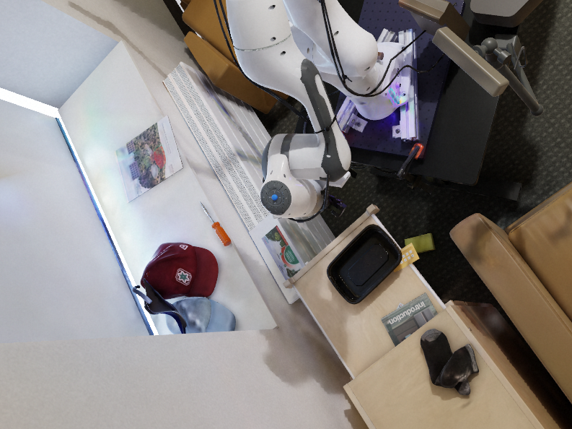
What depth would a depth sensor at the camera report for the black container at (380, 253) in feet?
5 feet
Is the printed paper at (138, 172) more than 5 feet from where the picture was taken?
yes
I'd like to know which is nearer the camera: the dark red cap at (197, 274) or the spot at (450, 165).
the spot at (450, 165)
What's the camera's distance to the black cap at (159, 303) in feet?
6 feet
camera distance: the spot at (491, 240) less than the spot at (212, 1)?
yes
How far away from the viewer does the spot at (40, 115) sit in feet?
7 feet
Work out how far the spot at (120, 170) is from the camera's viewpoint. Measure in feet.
7 feet
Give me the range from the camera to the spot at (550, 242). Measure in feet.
6 feet
